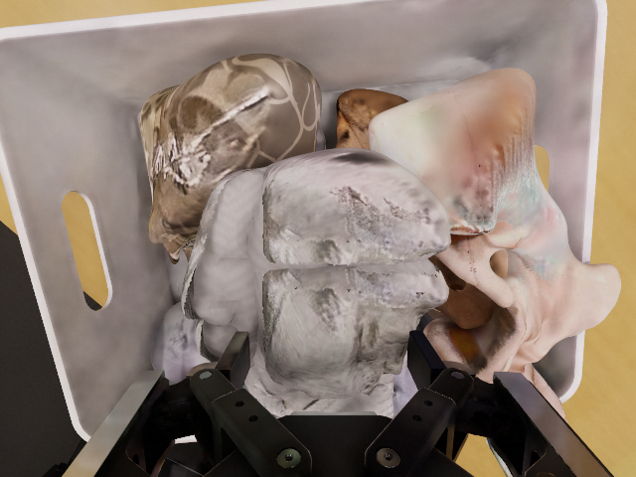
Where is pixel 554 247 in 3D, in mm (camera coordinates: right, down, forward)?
(155, 6, 209)

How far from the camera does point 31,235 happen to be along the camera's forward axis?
213 millimetres

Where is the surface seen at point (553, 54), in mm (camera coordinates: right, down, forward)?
(166, -130, 224)

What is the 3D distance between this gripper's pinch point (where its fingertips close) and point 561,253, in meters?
0.166

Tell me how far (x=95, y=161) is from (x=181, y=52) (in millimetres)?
130

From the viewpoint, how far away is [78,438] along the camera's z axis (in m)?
1.283

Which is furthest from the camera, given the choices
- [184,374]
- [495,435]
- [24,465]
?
[24,465]

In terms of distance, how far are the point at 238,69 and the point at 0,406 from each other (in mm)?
1765

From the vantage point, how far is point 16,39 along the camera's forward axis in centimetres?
19.0

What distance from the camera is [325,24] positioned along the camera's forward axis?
0.679 ft

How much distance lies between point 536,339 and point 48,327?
33.7 centimetres

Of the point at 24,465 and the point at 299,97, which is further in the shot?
the point at 24,465

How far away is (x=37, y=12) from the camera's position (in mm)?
330

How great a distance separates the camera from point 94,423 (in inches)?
9.78

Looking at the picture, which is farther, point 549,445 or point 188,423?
point 188,423

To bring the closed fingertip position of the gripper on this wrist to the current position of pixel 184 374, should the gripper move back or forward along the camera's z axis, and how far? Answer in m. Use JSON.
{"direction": "forward", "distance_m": 0.106}

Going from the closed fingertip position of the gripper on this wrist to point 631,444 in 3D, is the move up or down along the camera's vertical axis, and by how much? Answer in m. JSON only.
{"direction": "down", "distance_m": 0.227}

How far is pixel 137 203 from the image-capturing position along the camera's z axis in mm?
334

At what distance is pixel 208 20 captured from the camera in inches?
7.46

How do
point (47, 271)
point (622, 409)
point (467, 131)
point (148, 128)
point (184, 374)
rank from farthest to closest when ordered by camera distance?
point (622, 409), point (184, 374), point (148, 128), point (47, 271), point (467, 131)

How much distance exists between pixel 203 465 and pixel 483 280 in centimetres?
47.7

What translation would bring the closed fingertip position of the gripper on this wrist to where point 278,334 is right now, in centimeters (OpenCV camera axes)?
(-2.5, -0.9, -2.4)

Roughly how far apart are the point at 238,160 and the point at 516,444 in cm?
21.6

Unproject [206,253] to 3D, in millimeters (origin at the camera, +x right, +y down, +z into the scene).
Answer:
(-63, 9, 178)

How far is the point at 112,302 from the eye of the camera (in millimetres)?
284

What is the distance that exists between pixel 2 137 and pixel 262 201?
173 mm

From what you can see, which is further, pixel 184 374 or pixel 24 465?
pixel 24 465
